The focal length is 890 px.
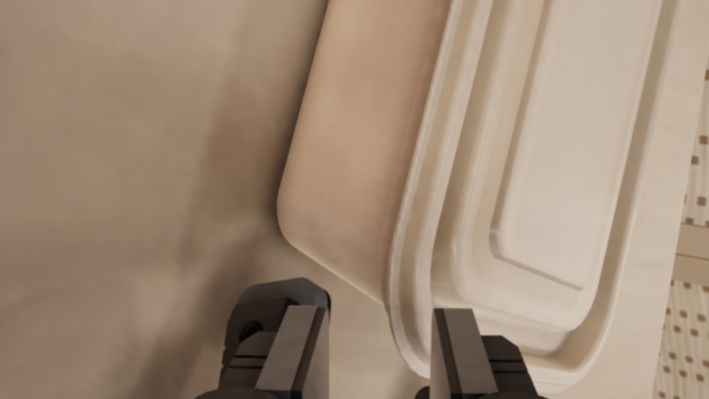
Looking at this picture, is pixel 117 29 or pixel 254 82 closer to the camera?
pixel 117 29

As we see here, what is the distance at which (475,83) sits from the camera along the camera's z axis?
0.19 m

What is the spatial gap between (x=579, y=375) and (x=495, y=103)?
0.10m

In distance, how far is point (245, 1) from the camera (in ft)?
0.69

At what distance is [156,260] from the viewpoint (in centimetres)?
19.9

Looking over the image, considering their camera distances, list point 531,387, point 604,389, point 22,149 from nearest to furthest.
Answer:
1. point 531,387
2. point 22,149
3. point 604,389

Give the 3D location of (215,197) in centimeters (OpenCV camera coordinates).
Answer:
(-3.3, 0.0, 21.1)

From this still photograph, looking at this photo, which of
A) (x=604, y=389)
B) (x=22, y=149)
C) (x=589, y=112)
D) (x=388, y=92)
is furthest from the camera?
(x=604, y=389)

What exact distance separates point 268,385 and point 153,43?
0.10 m

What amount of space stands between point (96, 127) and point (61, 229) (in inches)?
0.86

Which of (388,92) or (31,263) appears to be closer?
(31,263)

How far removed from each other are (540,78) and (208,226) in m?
0.09

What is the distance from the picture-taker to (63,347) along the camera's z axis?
18.3 cm

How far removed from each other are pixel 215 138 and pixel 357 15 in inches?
1.85

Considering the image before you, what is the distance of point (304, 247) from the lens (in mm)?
221

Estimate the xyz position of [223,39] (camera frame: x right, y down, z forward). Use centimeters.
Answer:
(-3.0, -3.7, 20.6)

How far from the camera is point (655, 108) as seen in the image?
0.902ft

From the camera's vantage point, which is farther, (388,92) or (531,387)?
(388,92)

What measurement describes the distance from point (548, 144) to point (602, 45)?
0.04m

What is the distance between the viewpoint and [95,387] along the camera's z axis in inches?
7.51

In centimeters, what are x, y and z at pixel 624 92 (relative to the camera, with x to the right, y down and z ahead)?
(7.6, -3.0, 24.7)

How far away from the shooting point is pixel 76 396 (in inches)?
7.37

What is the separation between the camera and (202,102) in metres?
0.20
